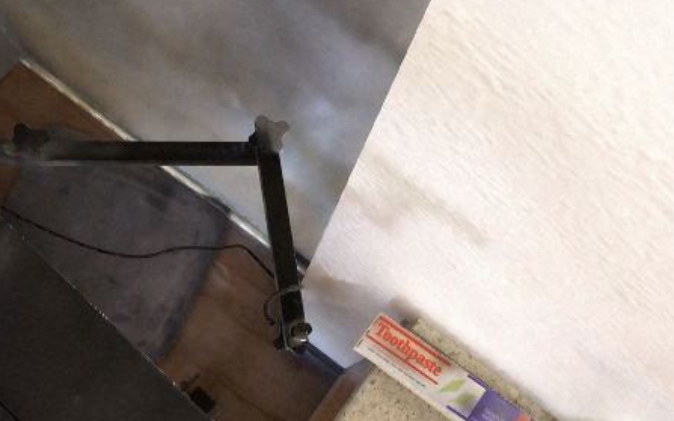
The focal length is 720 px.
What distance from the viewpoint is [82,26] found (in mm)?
1393

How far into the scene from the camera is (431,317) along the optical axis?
90.8 cm

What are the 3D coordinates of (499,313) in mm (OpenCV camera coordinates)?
(166, 105, 738)

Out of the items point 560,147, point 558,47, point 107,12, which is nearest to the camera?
point 558,47

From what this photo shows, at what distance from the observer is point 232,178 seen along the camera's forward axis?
1.607 metres

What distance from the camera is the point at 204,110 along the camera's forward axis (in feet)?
4.410

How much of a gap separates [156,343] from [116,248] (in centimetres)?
25.6

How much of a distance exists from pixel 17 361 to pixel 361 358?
699mm

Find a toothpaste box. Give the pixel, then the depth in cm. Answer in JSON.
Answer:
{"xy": [460, 385], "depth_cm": 88.6}

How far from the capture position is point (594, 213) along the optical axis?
469mm

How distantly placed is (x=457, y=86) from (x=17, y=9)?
4.671 ft

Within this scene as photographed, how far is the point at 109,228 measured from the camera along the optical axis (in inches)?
71.63

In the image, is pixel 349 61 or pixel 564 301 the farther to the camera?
pixel 349 61

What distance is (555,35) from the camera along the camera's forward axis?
1.172 ft

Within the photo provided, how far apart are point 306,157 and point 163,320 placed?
0.768 meters

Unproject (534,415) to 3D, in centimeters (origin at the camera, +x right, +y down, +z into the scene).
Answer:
(24.9, 25.8, 91.2)

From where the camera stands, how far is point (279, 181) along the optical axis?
0.693 metres

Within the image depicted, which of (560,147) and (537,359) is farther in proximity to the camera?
(537,359)
